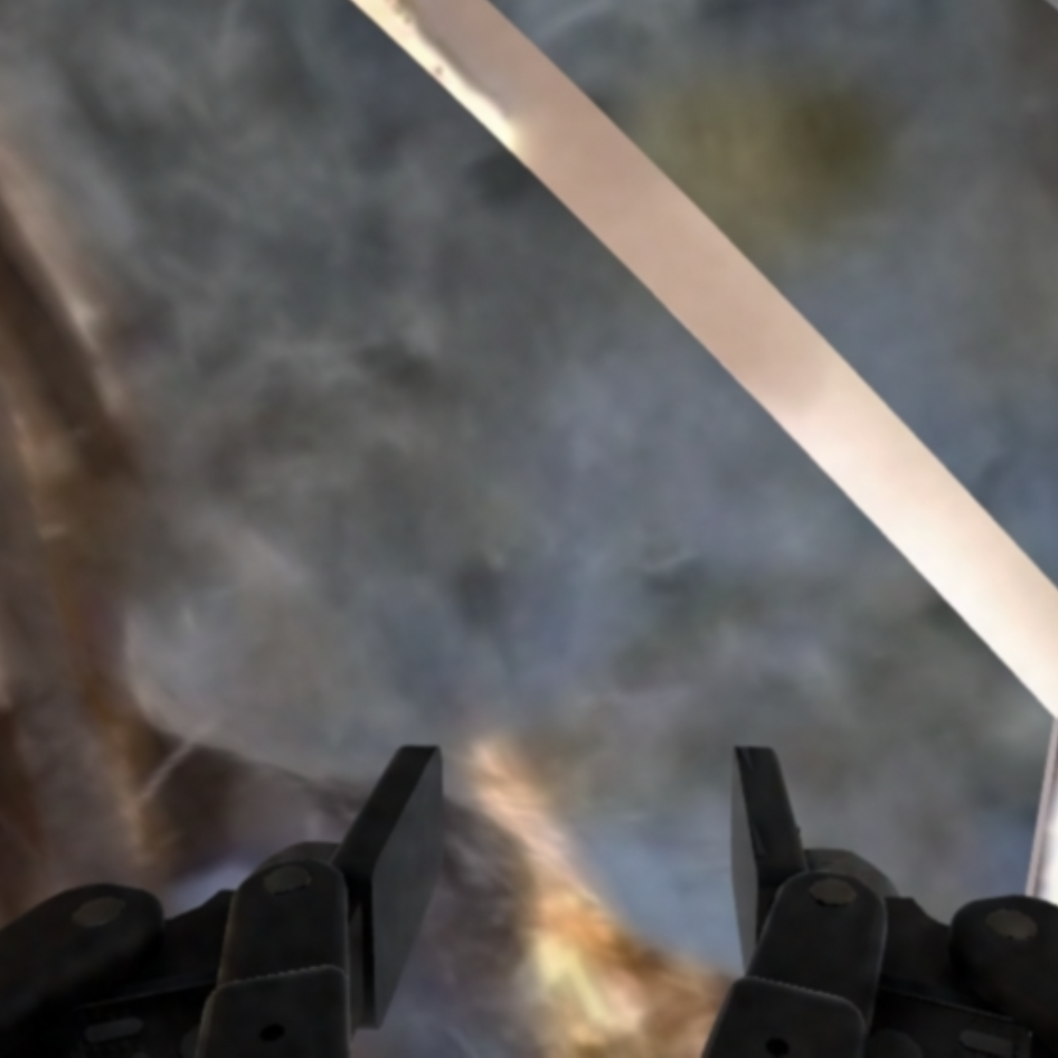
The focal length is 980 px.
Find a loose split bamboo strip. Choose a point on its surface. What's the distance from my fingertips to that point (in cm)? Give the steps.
Where the fingertips would meet: pixel (587, 799), depth ≈ 15.8 cm
Loose split bamboo strip: pixel (897, 481), depth ≈ 24.2 cm
Ahead = object depth - fingertip depth = 24.2 - 15.8 = 8.4 cm
Right of the fingertips ≈ 7.2 cm
Down from the fingertips ≈ -4.9 cm
Distance = √(ahead² + right² + down²) = √(8.4² + 7.2² + (-4.9)²) = 12.1 cm
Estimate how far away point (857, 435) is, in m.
0.241
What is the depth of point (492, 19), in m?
0.235
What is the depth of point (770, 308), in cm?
23.8
